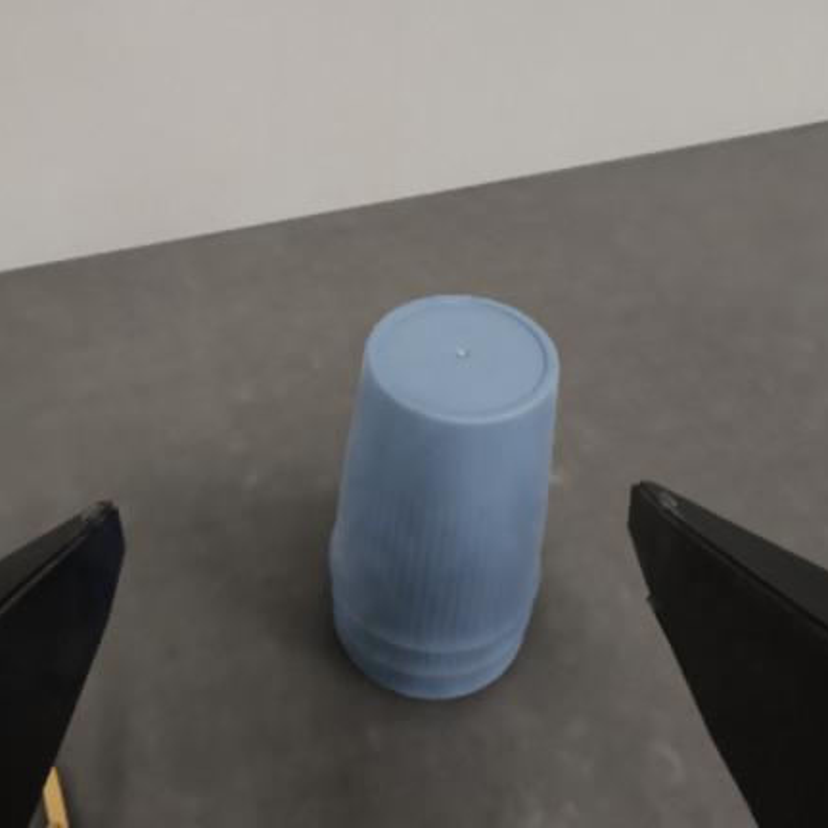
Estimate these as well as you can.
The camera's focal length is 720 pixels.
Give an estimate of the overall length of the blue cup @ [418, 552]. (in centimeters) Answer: 12.6 cm
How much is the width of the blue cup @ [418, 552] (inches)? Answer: 2.6 in
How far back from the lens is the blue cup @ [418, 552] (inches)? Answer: 9.0 in
